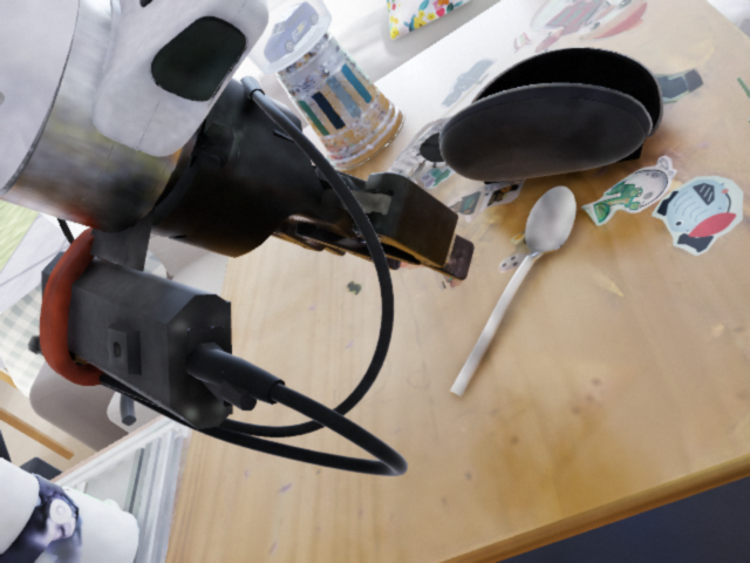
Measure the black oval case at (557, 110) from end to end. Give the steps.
Actual size ≈ 15.2 cm
Endpoints: (441, 129), (661, 95)
Size in pixels = √((661 − 441)² + (129 − 95)²) = 223 px
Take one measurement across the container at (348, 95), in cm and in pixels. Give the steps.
Actual size ≈ 7.7 cm
Endpoints: (310, 127), (370, 79)
Size in pixels = √((370 − 310)² + (127 − 79)²) = 77 px
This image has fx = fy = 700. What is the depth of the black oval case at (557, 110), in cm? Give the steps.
Depth = focal length × actual size ÷ size in pixels = 700 × 15.2 ÷ 223 = 47.7 cm
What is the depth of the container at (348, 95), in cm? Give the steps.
Depth = focal length × actual size ÷ size in pixels = 700 × 7.7 ÷ 77 = 70.0 cm
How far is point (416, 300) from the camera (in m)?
0.516
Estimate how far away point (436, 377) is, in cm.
45.3
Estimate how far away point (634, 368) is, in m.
0.371
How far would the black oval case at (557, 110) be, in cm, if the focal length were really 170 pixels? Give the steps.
Depth = focal length × actual size ÷ size in pixels = 170 × 15.2 ÷ 223 = 11.6 cm
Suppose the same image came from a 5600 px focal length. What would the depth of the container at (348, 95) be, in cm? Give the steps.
Depth = focal length × actual size ÷ size in pixels = 5600 × 7.7 ÷ 77 = 560.0 cm
